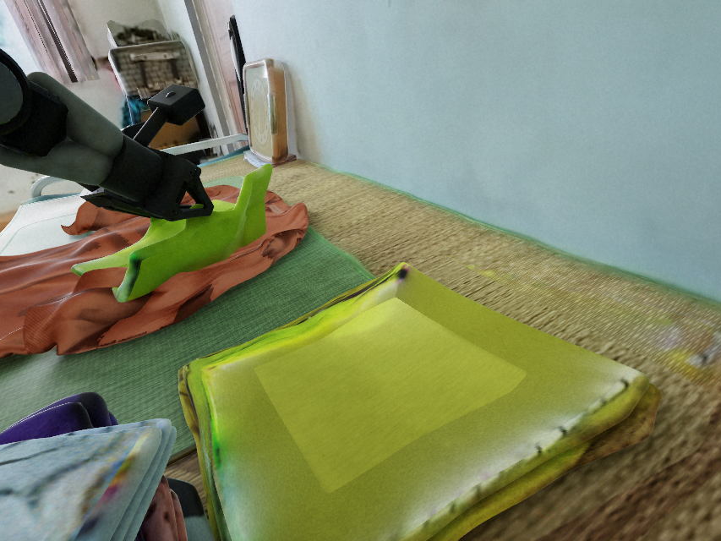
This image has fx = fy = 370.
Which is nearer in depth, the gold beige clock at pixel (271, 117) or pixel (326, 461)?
pixel (326, 461)
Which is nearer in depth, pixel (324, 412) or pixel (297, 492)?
pixel (297, 492)
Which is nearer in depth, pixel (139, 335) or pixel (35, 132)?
pixel (35, 132)
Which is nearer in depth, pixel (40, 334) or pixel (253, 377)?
pixel (253, 377)
